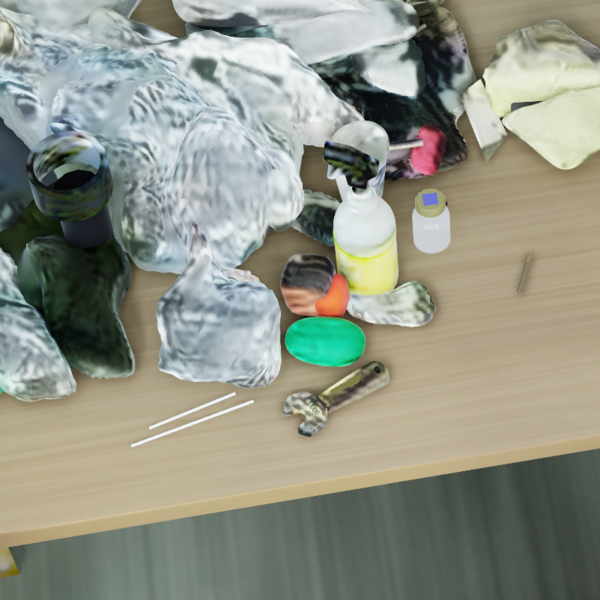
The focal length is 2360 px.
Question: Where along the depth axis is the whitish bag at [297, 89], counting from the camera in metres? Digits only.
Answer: 2.70

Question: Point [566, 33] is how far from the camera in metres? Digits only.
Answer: 2.79

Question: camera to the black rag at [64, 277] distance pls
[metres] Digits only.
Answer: 2.59

